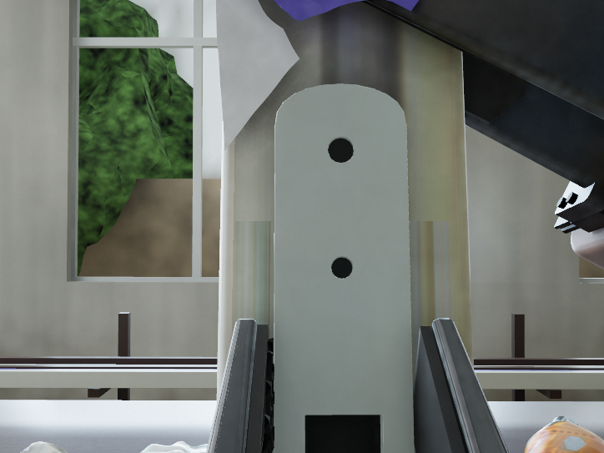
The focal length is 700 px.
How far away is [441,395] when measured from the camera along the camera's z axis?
114mm

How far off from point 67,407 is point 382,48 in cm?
119.4

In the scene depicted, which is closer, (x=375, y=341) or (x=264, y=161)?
(x=375, y=341)

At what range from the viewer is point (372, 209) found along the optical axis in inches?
5.56

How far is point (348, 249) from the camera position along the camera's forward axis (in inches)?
5.52

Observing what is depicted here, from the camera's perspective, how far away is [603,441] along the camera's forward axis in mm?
818

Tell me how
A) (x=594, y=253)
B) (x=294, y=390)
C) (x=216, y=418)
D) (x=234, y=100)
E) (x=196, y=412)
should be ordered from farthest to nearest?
1. (x=196, y=412)
2. (x=594, y=253)
3. (x=234, y=100)
4. (x=294, y=390)
5. (x=216, y=418)

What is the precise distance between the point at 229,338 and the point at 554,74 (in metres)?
0.10

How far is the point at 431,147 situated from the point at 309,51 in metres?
0.04

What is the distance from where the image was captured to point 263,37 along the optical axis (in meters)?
0.17

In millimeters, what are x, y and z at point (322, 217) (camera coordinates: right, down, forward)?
(4, -2, 141)

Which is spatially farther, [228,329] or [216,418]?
[228,329]

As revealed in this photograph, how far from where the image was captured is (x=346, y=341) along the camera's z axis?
0.452ft

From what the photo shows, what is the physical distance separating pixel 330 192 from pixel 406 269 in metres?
0.02

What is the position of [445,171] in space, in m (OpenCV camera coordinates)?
(0.036, -0.014, 0.174)

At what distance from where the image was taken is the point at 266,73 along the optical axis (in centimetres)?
16.7

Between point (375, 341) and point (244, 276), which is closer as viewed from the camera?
point (375, 341)

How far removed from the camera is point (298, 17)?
165mm

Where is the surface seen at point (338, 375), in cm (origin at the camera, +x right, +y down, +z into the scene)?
(0.7, 2.9, 13.7)

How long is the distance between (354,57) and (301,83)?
1.5 centimetres

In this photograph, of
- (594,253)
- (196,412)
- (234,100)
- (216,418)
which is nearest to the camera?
(216,418)

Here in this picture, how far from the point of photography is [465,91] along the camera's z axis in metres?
0.21
